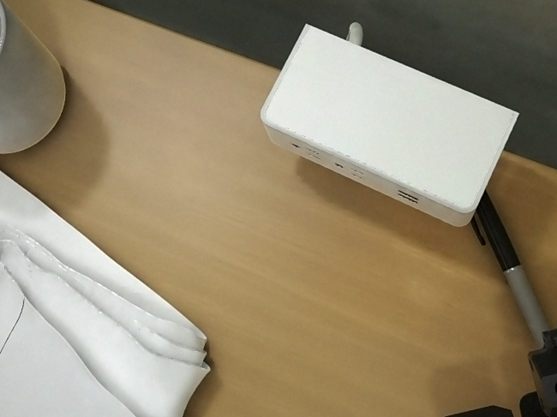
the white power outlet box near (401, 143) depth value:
52 centimetres
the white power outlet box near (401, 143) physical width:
8 centimetres
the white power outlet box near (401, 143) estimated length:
14 centimetres
